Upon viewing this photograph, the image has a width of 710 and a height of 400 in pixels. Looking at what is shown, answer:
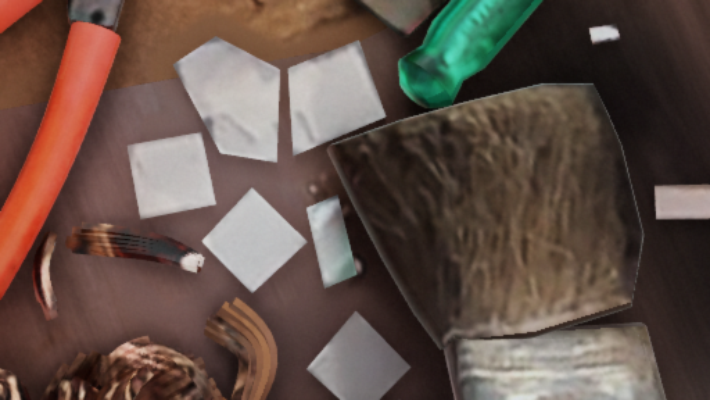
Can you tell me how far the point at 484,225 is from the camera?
419 millimetres

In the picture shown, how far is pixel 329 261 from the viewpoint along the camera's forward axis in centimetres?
43.9

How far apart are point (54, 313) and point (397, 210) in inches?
3.48

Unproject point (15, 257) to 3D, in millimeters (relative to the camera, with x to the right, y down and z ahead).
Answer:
(-83, 14, 422)

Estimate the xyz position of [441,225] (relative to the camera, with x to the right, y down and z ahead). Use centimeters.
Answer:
(2.1, 0.6, 42.1)

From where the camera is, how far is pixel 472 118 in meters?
0.432

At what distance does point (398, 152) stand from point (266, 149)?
3.6 cm

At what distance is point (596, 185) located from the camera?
0.422m

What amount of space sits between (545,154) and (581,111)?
0.050 ft

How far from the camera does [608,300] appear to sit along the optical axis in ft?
1.340

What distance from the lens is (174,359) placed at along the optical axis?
426mm

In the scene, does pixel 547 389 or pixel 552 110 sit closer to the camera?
pixel 547 389

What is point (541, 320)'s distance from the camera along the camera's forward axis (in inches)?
16.01

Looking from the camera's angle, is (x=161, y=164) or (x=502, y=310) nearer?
(x=502, y=310)

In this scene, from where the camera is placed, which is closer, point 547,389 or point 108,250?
point 547,389

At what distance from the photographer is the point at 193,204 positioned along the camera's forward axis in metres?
0.437

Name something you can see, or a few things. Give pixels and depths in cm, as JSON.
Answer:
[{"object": "curved brown scrap", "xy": [86, 240], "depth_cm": 43.3}, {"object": "light grey paper scrap", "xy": [358, 378], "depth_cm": 43.5}, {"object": "red handled wire cutters", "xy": [54, 161], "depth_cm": 42.6}, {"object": "green handled screwdriver", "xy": [477, 29], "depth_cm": 43.8}]
